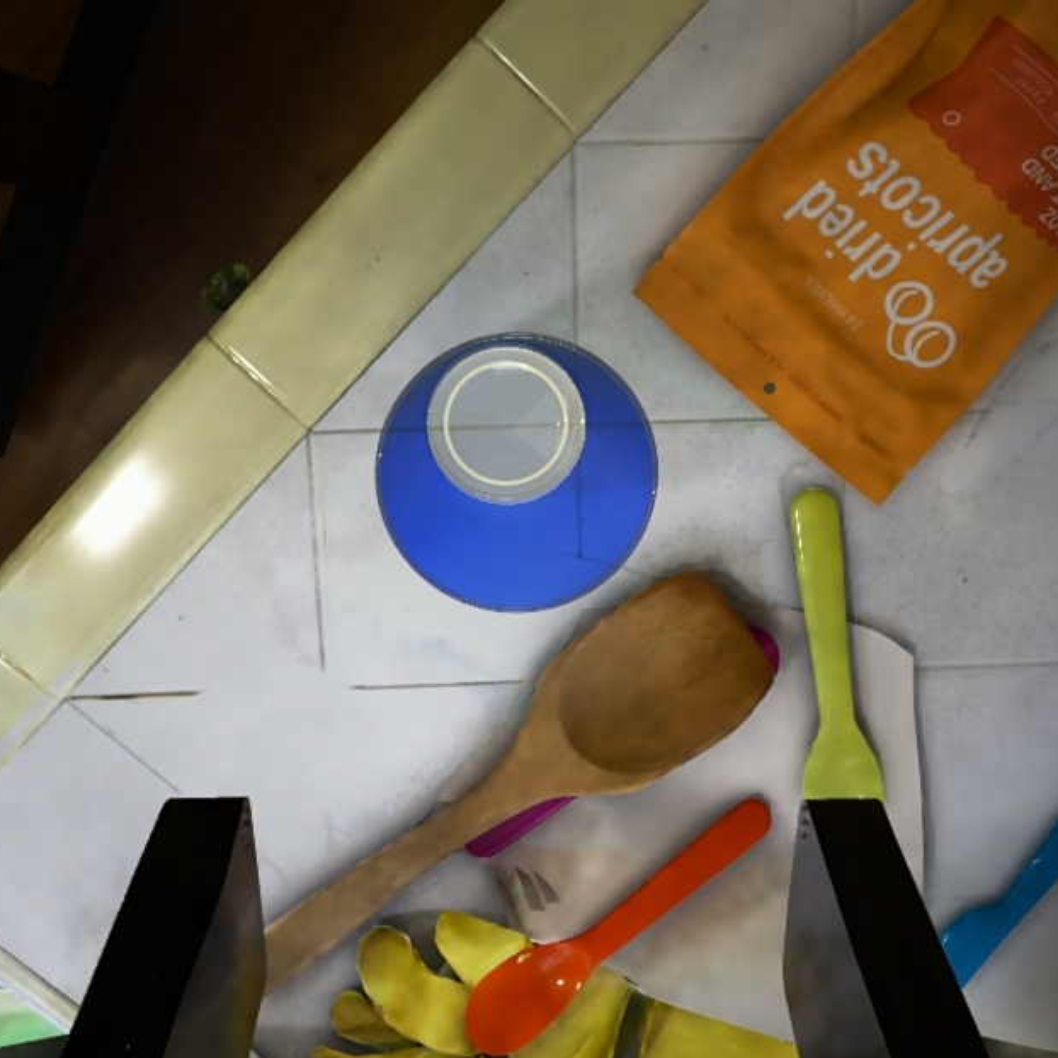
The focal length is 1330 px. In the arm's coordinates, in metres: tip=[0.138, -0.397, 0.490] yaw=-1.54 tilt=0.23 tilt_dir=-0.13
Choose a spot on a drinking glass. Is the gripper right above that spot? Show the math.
Drinking glass: pixel (475, 458)
Spot straight below the gripper: (478, 390)
Gap right in the image ≈ -0.001 m
Gap up in the image ≈ -0.027 m
Image right, in the arm's axes = (cos(yaw), sin(yaw)) = (cos(-1.54), sin(-1.54)) = (0.031, -1.000)
Image up, in the arm's axes = (-sin(yaw), cos(yaw)) = (1.000, 0.031)
Move = gap right × image right + gap up × image up = -0.001 × (0.031, -1.000) + (-0.027) × (1.000, 0.031) = (-0.027, 0.000) m
Target = tip + move = (0.138, -0.397) + (-0.027, 0.000) = (0.111, -0.397) m
Length of the move = √((-0.027)² + 0.000²) = 0.027 m
Lined up (within 0.02 m)? 0.027 ≥ 0.02, so no
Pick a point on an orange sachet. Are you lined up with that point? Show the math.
Orange sachet: pixel (972, 148)
Spot straight below the gripper: (478, 390)
Gap right in the image ≈ 0.181 m
Gap up in the image ≈ 0.089 m
Image right, in the arm's axes = (cos(yaw), sin(yaw)) = (cos(-1.54), sin(-1.54)) = (0.031, -1.000)
Image up, in the arm's axes = (-sin(yaw), cos(yaw)) = (1.000, 0.031)
Move = gap right × image right + gap up × image up = 0.181 × (0.031, -1.000) + 0.089 × (1.000, 0.031) = (0.095, -0.178) m
Target = tip + move = (0.138, -0.397) + (0.095, -0.178) = (0.233, -0.575) m
Length of the move = √(0.095² + (-0.178)²) = 0.202 m
Lined up (within 0.02 m)? 0.202 ≥ 0.02, so no
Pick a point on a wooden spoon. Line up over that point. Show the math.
Wooden spoon: pixel (664, 635)
Spot straight below the gripper: (478, 390)
Gap right in the image ≈ 0.075 m
Gap up in the image ≈ -0.100 m
Image right, in the arm's axes = (cos(yaw), sin(yaw)) = (cos(-1.54), sin(-1.54)) = (0.031, -1.000)
Image up, in the arm's axes = (-sin(yaw), cos(yaw)) = (1.000, 0.031)
Move = gap right × image right + gap up × image up = 0.075 × (0.031, -1.000) + (-0.100) × (1.000, 0.031) = (-0.098, -0.078) m
Target = tip + move = (0.138, -0.397) + (-0.098, -0.078) = (0.040, -0.475) m
Length of the move = √((-0.098)² + (-0.078)²) = 0.125 m
Lined up before moving (within 0.02 m)? 0.125 ≥ 0.02, so no
